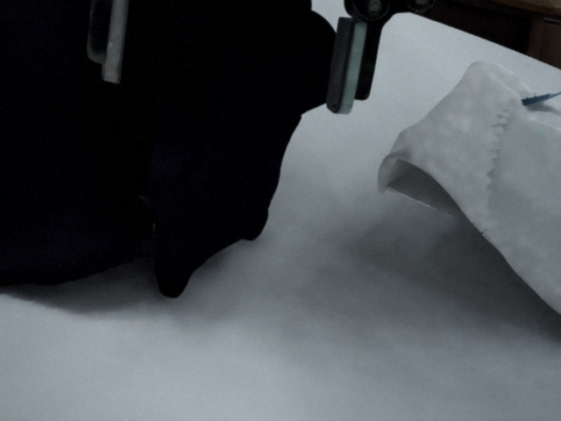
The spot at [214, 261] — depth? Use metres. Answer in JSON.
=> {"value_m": 0.742}
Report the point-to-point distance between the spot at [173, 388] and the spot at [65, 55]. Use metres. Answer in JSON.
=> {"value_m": 0.138}
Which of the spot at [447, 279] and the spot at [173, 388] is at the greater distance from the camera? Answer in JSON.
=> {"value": "spot at [447, 279]"}
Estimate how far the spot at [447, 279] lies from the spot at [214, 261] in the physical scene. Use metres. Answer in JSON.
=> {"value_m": 0.117}
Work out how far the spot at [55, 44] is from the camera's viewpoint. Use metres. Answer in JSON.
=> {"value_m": 0.659}
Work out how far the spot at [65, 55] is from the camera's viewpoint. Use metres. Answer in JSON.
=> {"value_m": 0.660}
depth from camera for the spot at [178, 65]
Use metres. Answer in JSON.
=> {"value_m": 0.683}
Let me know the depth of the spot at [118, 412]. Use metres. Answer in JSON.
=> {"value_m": 0.616}
